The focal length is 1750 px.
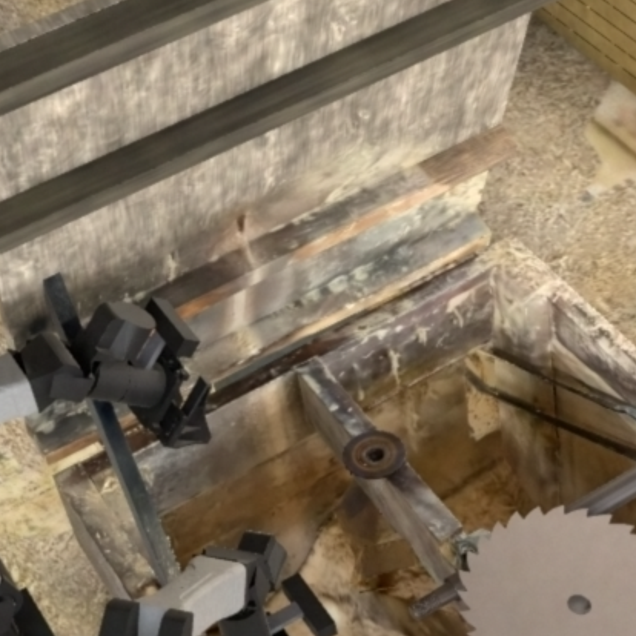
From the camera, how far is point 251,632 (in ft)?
6.755

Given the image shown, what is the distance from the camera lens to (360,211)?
2.408 meters

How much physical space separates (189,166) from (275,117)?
0.115 metres

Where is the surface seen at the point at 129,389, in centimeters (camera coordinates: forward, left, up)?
(212.9, 22.8, -8.6)

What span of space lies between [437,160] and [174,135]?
1.851ft

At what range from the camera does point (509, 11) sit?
83.45 inches

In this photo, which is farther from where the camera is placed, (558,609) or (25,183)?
(558,609)

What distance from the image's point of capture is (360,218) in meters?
2.402

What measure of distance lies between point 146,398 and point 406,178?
1.725 ft

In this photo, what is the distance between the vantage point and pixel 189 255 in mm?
2310

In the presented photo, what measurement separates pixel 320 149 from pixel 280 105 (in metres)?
0.239

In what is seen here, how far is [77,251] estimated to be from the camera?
2136 mm

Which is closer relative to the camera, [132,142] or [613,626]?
[132,142]

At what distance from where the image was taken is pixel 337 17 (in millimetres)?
2005

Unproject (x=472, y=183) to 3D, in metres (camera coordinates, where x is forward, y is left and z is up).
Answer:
(2.614, -0.231, 0.202)

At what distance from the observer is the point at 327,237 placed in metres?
2.390

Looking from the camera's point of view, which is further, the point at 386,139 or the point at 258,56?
the point at 386,139
